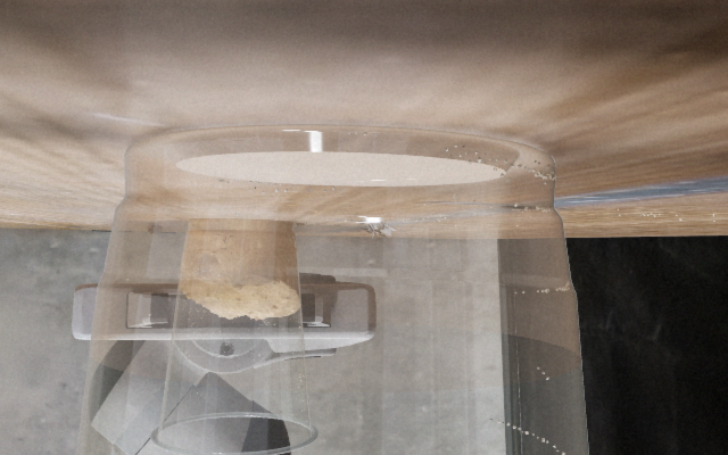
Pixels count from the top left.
<question>What is the true 3D distance from the surface at (598,443) to the surface at (17,113)?
A. 419 mm
B. 785 mm</question>
<answer>B</answer>
<question>I need to know: is the surface at (573,185) nearer the camera than the surface at (667,418) is?
A. No
B. Yes</question>
<answer>B</answer>
<question>camera to the surface at (598,443) distance pls
A. 1176 mm
B. 770 mm
C. 329 mm
D. 504 mm</question>
<answer>B</answer>
<question>What's the camera depth reading for the surface at (46,440)?
A. 2938 mm
B. 1677 mm
C. 958 mm
D. 547 mm</question>
<answer>C</answer>
<question>Depth-wise, the surface at (612,273) or the surface at (651,63): which comes first?
A. the surface at (612,273)
B. the surface at (651,63)</question>
<answer>B</answer>
<question>Judge whether the surface at (17,113) lies more than 48 mm away from the camera.
A. Yes
B. No</question>
<answer>A</answer>
